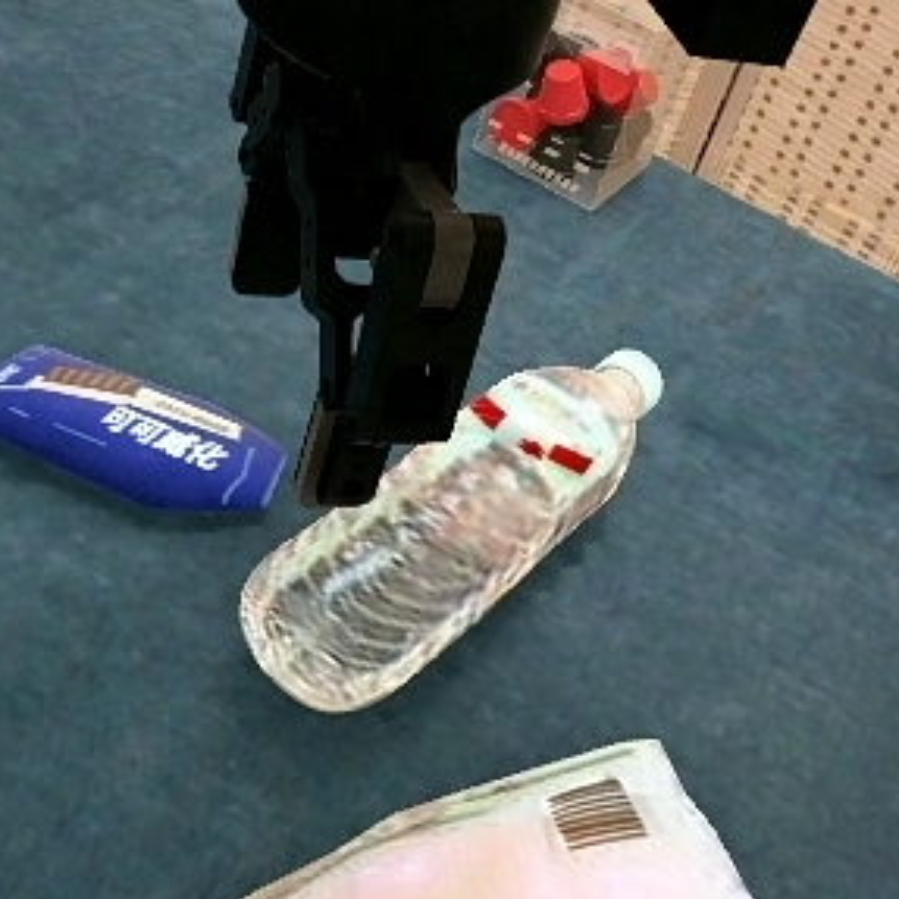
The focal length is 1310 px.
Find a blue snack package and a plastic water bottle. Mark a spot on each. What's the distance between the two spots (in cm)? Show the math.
Blue snack package: at (108, 443), depth ≈ 49.7 cm
Plastic water bottle: at (477, 505), depth ≈ 46.4 cm
Gap across the image ≈ 14.1 cm
Depth gap = 49.7 − 46.4 = 3.3 cm
Distance = √(gap across the image² + depth gap²) = √(14.1² + 3.3²) = 14.5 cm
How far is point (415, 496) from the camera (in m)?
0.456
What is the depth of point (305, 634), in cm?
43.2
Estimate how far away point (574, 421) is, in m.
0.509
